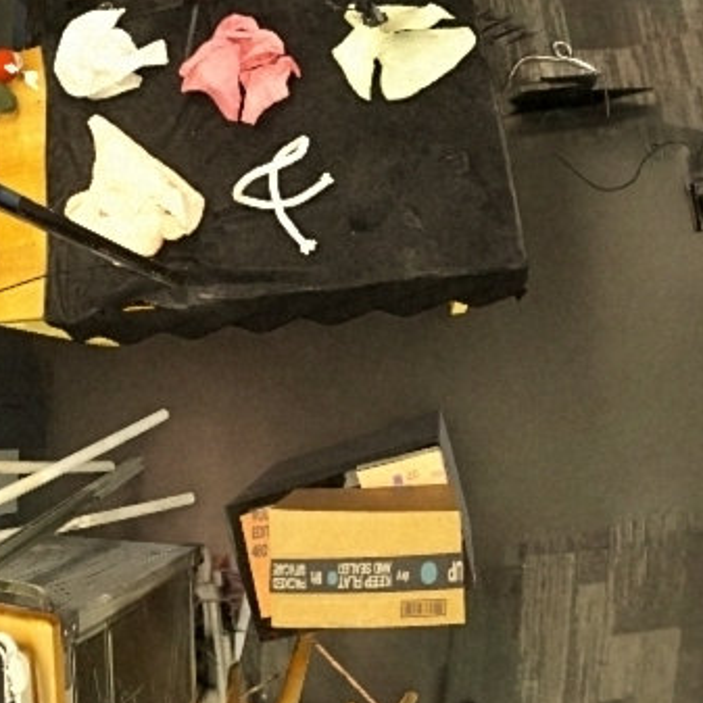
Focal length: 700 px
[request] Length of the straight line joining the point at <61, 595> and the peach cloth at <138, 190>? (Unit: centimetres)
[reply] approximately 84 cm
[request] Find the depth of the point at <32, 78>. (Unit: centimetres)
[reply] approximately 126 cm
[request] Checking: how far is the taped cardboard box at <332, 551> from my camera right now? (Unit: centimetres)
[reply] approximately 121 cm
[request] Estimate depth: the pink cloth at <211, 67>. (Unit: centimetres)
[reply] approximately 113 cm
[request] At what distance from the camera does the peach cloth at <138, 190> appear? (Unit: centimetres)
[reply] approximately 117 cm
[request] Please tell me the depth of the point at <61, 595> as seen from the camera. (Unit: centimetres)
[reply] approximately 131 cm
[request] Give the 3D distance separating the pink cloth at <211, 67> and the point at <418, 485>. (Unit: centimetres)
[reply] approximately 91 cm
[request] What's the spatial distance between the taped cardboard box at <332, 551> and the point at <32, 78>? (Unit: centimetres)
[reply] approximately 111 cm
